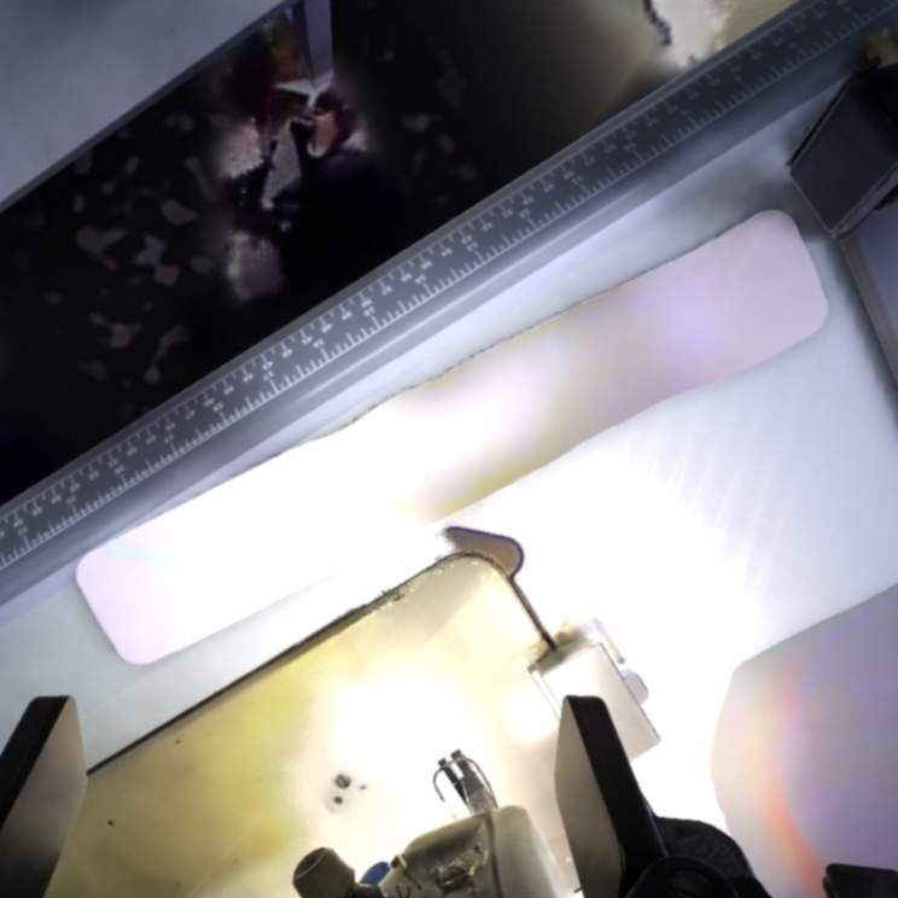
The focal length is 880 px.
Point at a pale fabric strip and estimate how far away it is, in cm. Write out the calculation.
Location: (141, 595)
Opposite edges: (97, 621), (812, 260)
Apparent size = sqrt((812 - 97)**2 + (621 - 260)**2) = 801 px
True size ~ 33.9 cm
Depth = focal length * true size / apparent size = 880 * 33.9 / 801 = 37.2 cm
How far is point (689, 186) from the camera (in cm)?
36.1
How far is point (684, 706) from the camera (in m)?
0.399
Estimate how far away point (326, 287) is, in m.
1.092
